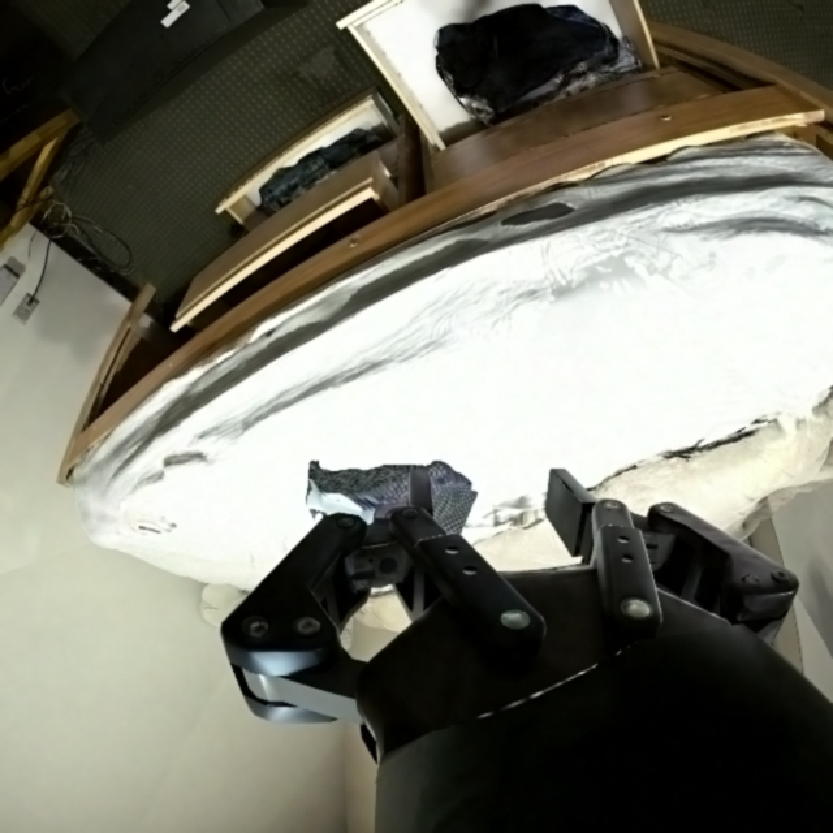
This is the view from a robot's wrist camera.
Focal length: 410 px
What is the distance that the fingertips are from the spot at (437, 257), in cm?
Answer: 37.6 centimetres
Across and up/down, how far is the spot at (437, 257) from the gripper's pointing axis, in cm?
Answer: left 0.1 centimetres; up 13.7 centimetres
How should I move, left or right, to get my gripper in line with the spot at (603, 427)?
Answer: right
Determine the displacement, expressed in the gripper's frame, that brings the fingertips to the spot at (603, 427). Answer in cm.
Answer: right 20.3 centimetres; down 6.2 centimetres; forward 29.8 centimetres
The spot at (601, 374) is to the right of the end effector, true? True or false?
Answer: true
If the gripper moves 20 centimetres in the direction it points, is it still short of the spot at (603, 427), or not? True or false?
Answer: true
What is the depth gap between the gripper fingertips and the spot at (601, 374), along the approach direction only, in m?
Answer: 0.232 metres
